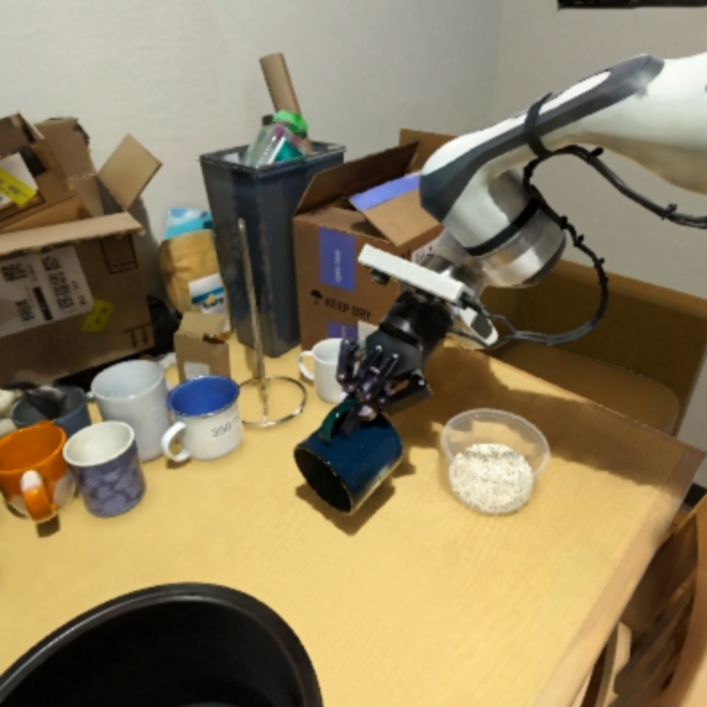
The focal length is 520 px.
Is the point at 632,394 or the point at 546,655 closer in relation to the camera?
the point at 546,655

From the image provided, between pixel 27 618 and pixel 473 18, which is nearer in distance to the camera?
pixel 27 618

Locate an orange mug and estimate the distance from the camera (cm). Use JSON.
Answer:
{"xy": [38, 450], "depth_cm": 71.5}

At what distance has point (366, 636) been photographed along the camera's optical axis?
550 mm

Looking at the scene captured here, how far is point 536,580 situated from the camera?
593 millimetres

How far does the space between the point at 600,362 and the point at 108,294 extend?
129.8 centimetres

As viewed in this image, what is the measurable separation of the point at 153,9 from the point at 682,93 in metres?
0.83

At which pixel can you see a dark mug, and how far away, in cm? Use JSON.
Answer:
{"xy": [366, 468], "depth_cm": 59.2}

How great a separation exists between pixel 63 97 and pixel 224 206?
11.03 inches

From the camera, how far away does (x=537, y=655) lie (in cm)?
52.5

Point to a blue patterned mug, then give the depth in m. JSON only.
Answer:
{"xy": [86, 457], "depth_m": 0.703}

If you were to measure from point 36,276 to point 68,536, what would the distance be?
329 millimetres

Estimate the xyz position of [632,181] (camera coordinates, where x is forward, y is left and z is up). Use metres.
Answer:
(1.364, -0.771, 0.475)

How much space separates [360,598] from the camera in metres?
0.58

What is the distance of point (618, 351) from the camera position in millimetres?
1463

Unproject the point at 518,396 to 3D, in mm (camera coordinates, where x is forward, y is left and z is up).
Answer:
(879, -283, -72)

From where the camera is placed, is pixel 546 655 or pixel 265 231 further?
pixel 265 231

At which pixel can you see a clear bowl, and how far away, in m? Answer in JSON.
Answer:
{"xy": [466, 480], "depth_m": 0.651}

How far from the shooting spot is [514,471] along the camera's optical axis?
2.322ft

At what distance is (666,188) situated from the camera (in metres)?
1.31

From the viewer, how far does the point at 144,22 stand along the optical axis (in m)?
0.83
